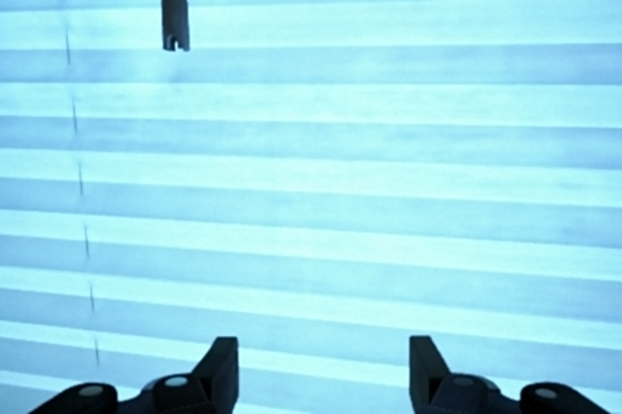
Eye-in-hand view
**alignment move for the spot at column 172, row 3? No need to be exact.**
left: 7 centimeters, up: 14 centimeters

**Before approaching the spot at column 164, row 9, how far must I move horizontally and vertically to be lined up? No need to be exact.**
left: 7 centimeters, up: 14 centimeters

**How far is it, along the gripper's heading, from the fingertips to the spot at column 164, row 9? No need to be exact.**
about 6 centimeters

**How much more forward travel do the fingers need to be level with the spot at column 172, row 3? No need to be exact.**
about 6 centimeters

